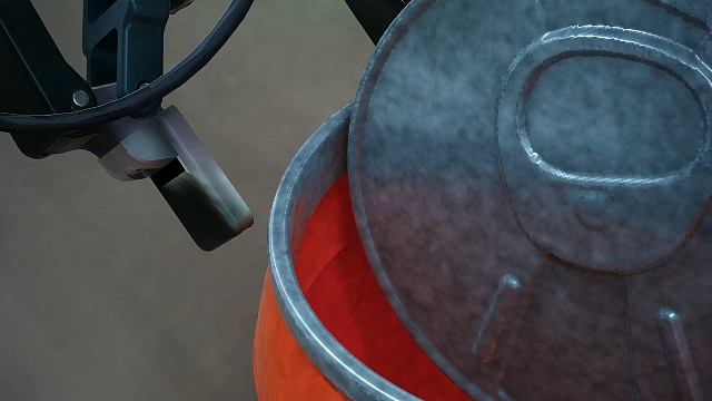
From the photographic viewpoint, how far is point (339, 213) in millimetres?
491

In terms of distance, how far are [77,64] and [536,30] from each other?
505mm

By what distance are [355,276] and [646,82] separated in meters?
0.141

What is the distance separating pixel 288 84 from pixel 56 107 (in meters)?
0.430

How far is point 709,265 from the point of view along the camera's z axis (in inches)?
16.42

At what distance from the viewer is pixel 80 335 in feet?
2.368

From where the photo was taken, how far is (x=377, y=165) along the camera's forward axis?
0.459m

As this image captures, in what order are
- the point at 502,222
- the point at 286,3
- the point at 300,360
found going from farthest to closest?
the point at 286,3 → the point at 502,222 → the point at 300,360

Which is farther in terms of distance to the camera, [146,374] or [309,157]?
[146,374]

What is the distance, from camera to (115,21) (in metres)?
0.459

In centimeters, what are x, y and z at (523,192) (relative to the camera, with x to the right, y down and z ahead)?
(4.2, -0.2, 43.1)

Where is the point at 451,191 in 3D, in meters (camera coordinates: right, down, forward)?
(0.025, -0.002, 0.447)

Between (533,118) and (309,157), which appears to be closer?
(533,118)

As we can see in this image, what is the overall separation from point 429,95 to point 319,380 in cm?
8.2

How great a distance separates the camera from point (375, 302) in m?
0.533

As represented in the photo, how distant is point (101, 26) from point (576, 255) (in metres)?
0.143

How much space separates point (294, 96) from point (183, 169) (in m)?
0.386

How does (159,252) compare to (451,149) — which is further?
(159,252)

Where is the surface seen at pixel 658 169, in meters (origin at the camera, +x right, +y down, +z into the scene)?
(0.072, -0.007, 0.412)

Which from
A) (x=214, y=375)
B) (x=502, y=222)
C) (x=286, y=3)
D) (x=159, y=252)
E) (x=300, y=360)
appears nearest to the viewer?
(x=300, y=360)

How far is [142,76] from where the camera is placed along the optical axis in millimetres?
451

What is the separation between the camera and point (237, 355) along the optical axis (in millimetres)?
708

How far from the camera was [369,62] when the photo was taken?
44.6 centimetres
